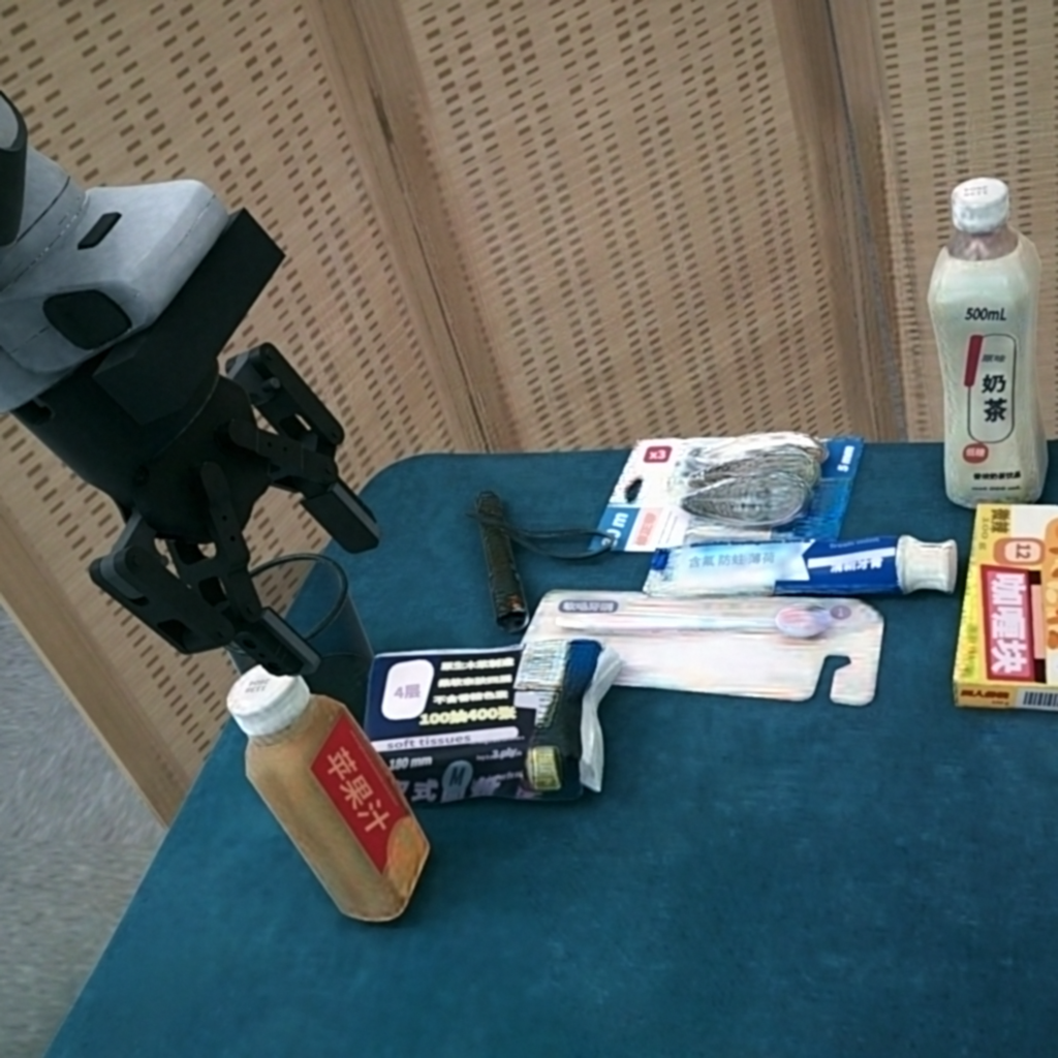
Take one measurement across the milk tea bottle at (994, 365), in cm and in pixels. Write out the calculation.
Actual span: about 6.2 cm
Edges: (941, 367), (1036, 364)
Span in pixels = sqrt((1036 - 941)^2 + (367 - 364)^2) = 95 px
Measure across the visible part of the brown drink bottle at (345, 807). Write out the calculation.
Actual span: about 6.6 cm
Edges: (294, 844), (393, 775)
Span in pixels = sqrt((393 - 294)^2 + (844 - 775)^2) = 121 px
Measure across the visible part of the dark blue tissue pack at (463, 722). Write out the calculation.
Actual span: about 14.5 cm
Edges: (363, 726), (597, 718)
Span in pixels = sqrt((597 - 363)^2 + (726 - 718)^2) = 234 px
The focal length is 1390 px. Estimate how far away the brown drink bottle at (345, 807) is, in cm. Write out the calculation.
Depth = focal length * actual span / span in pixels = 1390 * 6.6 / 121 = 75.8 cm
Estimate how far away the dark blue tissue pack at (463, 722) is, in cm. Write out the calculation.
Depth = focal length * actual span / span in pixels = 1390 * 14.5 / 234 = 86.1 cm
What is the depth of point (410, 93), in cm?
121.9
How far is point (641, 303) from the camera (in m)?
1.482
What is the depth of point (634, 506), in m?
1.012
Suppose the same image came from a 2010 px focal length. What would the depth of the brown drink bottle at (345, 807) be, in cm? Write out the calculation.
Depth = focal length * actual span / span in pixels = 2010 * 6.6 / 121 = 109.6 cm
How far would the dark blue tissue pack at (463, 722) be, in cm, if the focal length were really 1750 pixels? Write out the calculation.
Depth = focal length * actual span / span in pixels = 1750 * 14.5 / 234 = 108.4 cm
